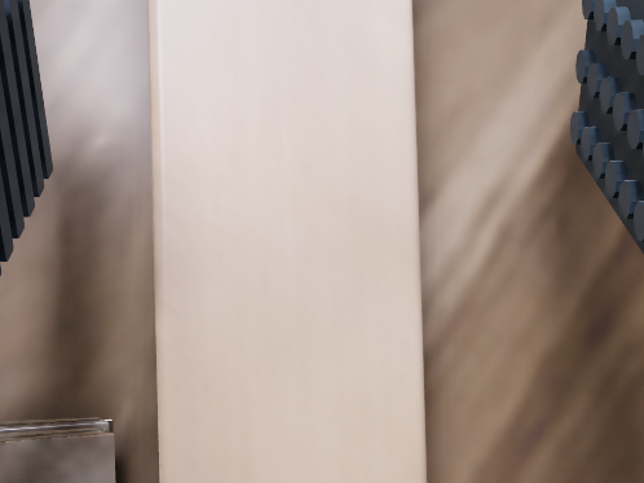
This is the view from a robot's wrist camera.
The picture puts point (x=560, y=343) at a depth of 12.3 centimetres.
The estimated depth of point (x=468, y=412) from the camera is 12.2 centimetres.
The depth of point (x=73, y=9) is 12.4 centimetres.
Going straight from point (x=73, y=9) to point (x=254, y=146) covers 3.2 centimetres.
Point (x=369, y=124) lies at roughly 11.1 centimetres from the camera.
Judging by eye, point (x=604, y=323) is 12.3 centimetres from the camera.
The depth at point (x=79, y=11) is 12.4 centimetres.
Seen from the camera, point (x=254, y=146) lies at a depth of 11.0 centimetres.
